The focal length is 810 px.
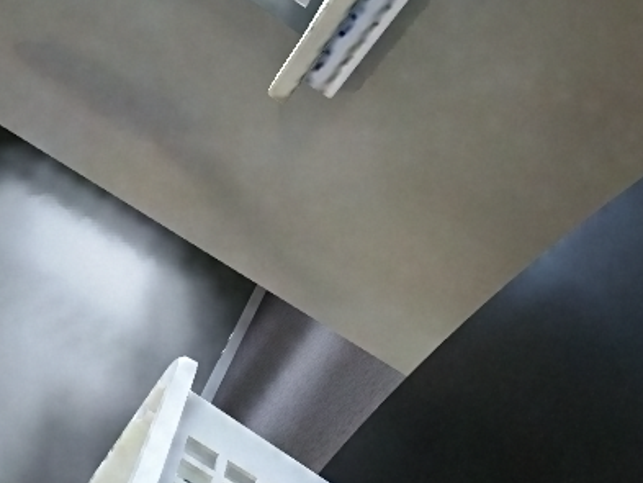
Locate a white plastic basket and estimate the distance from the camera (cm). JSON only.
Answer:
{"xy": [182, 441], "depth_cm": 33.3}

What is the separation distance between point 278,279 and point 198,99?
276mm

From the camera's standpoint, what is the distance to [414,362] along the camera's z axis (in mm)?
1030

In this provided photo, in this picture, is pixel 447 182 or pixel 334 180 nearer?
pixel 447 182

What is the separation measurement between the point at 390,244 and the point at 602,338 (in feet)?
1.91

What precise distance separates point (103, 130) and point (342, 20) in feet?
1.22

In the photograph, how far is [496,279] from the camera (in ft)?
2.81

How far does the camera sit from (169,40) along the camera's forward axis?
762 millimetres

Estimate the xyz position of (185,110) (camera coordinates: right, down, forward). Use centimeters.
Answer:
(-13.9, -13.4, 82.7)

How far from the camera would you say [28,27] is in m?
0.81

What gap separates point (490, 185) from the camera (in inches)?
29.89

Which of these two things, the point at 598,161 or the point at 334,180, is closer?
the point at 598,161

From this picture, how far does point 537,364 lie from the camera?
1.062 ft

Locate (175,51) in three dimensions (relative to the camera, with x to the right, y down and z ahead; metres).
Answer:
(-0.139, -0.181, 0.770)

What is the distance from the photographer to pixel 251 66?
751mm

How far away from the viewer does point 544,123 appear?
686 millimetres

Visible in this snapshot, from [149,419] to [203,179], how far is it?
1.763ft

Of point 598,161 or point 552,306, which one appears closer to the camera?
point 552,306
